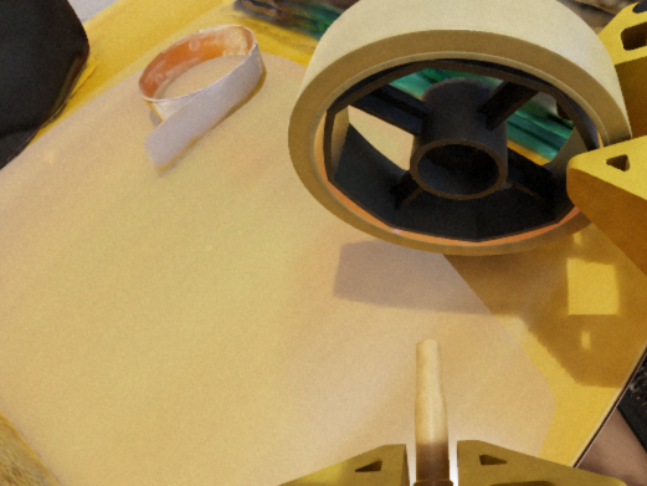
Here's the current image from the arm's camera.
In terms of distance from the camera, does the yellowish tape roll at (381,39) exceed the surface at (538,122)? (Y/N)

N

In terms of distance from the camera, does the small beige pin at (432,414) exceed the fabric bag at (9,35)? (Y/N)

N

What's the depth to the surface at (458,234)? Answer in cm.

It's about 15 cm away.

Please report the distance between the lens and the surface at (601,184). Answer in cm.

Approximately 9 cm.

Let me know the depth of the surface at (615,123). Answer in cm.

That's 9 cm.

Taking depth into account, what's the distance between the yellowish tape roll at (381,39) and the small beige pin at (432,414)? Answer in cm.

My estimate is 8 cm.

